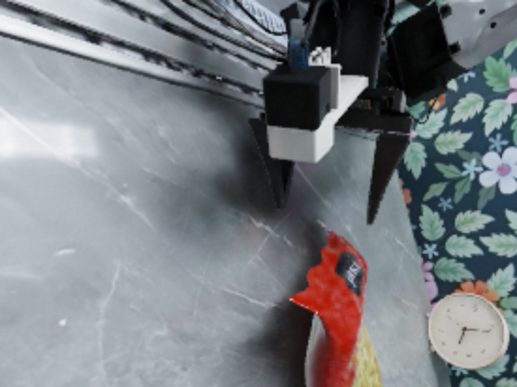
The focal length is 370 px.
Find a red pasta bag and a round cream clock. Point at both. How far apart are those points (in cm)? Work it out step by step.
Red pasta bag: at (343, 277), depth ≈ 28.8 cm
Round cream clock: at (457, 316), depth ≈ 63.7 cm
Offset in the image plane ≈ 26.4 cm
Depth offset = 63.7 - 28.8 = 34.9 cm
Straight-line distance = √(offset in the image plane² + depth offset²) = √(26.4² + 34.9²) = 43.8 cm
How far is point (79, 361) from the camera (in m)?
0.177
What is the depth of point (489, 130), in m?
0.723
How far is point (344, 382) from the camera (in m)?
0.258
